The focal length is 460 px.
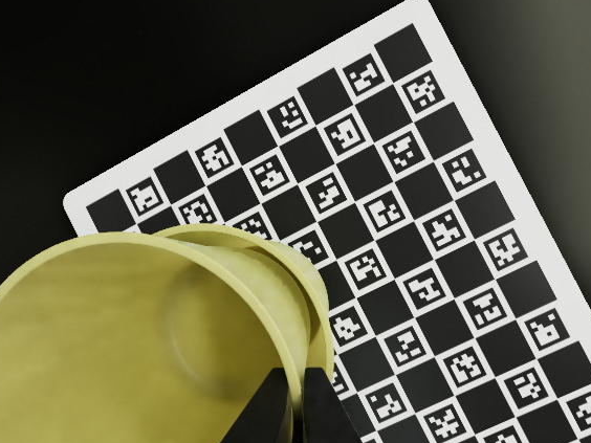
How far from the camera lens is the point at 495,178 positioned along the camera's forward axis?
0.662 ft

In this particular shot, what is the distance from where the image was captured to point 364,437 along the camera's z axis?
214 mm

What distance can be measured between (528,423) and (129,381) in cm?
17.1

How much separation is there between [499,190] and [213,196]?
5.21 inches

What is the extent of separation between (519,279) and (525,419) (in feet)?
0.21

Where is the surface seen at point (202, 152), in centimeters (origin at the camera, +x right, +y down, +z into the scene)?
(-4.4, -3.3, 22.5)

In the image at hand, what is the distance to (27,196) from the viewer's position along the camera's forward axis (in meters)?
0.25

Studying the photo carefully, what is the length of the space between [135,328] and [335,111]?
126 mm

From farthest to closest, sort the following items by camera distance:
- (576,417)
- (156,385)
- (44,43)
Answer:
(44,43) → (576,417) → (156,385)

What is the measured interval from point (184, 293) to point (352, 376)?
0.09 m

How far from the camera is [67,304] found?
0.415 ft

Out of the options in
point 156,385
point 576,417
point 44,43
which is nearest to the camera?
point 156,385

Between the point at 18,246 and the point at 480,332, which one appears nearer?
the point at 480,332

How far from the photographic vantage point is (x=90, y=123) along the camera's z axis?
24.2 centimetres

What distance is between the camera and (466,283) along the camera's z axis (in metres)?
0.20

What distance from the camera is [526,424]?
0.660 ft

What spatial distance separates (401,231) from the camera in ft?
0.69

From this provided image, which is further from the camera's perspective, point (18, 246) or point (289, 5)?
point (18, 246)

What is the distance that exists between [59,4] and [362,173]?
0.18 m

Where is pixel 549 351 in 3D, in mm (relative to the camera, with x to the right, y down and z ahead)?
(114, 58, 199)

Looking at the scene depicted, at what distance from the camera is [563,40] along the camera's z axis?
0.20 metres

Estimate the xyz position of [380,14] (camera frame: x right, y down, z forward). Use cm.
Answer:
(4.0, -9.7, 21.6)

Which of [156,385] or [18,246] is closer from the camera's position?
[156,385]
